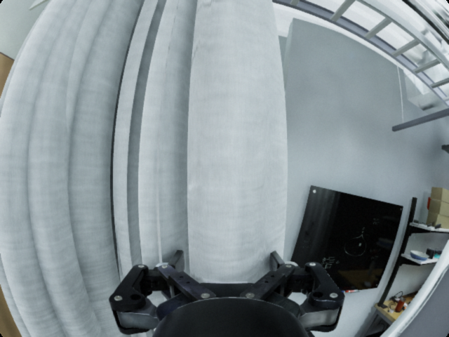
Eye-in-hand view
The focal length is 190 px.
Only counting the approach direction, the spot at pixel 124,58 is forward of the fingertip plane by 0.8 centimeters.
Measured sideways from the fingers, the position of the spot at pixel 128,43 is 14.2 centimeters to the left.
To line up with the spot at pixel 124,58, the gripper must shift left.
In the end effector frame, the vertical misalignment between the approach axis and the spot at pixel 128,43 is 27.7 centimeters up.
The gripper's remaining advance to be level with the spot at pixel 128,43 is 0.8 centimeters.
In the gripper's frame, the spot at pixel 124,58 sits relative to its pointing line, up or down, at 24.9 centimeters up.
